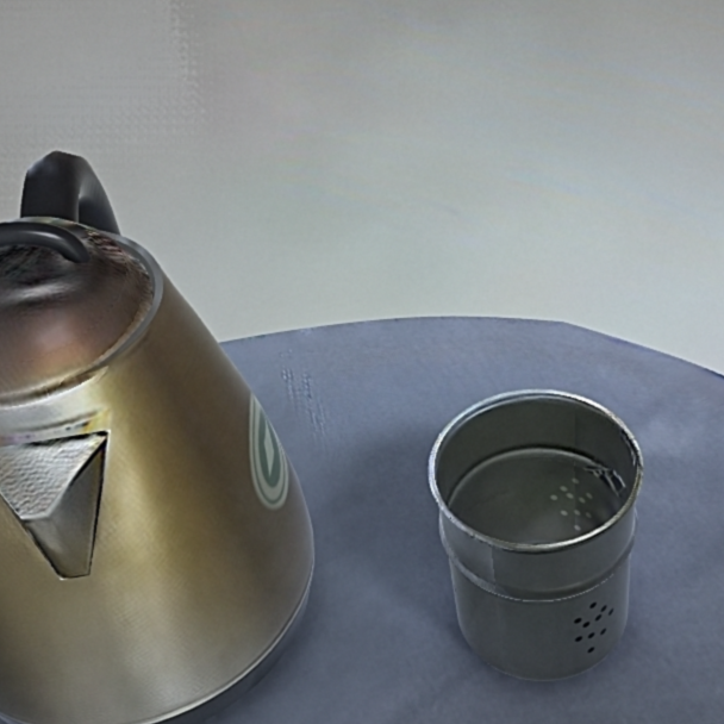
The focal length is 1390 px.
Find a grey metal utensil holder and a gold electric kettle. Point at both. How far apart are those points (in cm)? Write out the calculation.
Grey metal utensil holder: at (554, 488), depth: about 62.8 cm
Gold electric kettle: at (180, 530), depth: about 53.4 cm
Difference in the image plane: about 15.3 cm
Depth difference = 62.8 - 53.4 = 9.4 cm
Total distance = sqrt(difference in the image plane^2 + depth difference^2) = sqrt(15.3^2 + 9.4^2) = 18.0 cm
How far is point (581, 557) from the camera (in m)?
0.54
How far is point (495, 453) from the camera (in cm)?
61.2
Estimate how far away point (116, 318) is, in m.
0.50
